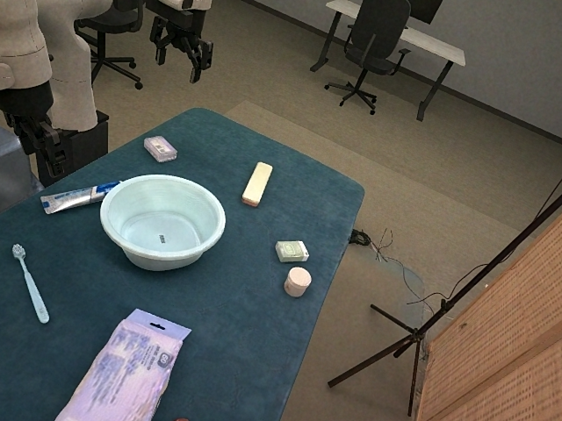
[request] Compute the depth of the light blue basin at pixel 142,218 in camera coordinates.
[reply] 87.7cm
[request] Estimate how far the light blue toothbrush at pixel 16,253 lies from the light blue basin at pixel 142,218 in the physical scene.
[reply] 25.5cm
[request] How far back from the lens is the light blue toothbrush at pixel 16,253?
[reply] 70.4cm
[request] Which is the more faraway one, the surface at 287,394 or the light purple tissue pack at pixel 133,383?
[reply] The surface at 287,394
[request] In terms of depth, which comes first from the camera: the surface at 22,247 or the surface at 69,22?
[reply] The surface at 22,247
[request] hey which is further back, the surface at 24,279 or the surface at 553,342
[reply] The surface at 553,342
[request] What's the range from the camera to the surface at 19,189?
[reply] 98.8cm
